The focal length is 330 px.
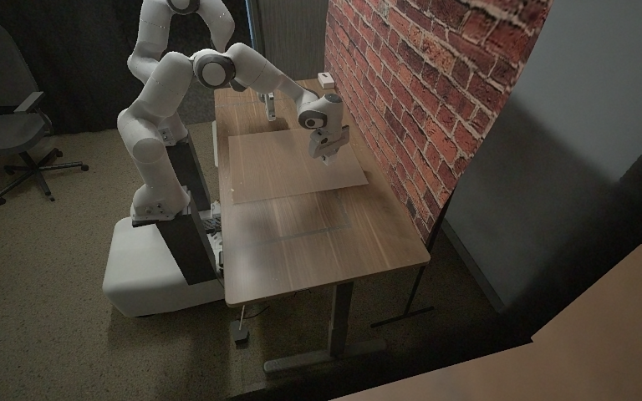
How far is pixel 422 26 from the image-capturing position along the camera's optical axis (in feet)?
3.445

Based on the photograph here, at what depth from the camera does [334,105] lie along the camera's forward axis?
1.225 metres

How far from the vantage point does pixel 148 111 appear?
106.2 centimetres

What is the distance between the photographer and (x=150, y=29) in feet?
4.330

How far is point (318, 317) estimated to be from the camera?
191.0 centimetres

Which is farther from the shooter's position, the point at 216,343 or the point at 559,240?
the point at 216,343

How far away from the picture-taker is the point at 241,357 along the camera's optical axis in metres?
1.751

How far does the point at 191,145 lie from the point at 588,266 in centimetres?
191.2

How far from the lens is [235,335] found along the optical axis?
5.821 ft

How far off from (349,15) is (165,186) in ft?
4.034

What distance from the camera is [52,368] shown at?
67.15 inches

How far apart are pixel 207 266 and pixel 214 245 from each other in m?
0.287

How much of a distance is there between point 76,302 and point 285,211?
1.562m

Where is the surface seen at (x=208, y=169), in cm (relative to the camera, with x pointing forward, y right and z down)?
(281.8, -96.4, -26.9)

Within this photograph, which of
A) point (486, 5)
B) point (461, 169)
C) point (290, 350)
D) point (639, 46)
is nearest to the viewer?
point (486, 5)

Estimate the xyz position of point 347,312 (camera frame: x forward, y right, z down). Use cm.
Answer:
(140.0, 11.2, 47.9)

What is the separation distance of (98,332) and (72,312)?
9.26 inches

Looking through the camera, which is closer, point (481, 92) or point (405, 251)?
point (481, 92)

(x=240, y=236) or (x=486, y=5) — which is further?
(x=240, y=236)

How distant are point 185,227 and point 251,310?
797 millimetres

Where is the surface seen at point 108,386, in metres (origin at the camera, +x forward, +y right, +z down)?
(1.649, -1.067, 0.933)

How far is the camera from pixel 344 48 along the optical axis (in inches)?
70.83

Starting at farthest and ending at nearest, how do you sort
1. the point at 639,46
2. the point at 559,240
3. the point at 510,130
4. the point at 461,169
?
the point at 510,130
the point at 559,240
the point at 639,46
the point at 461,169
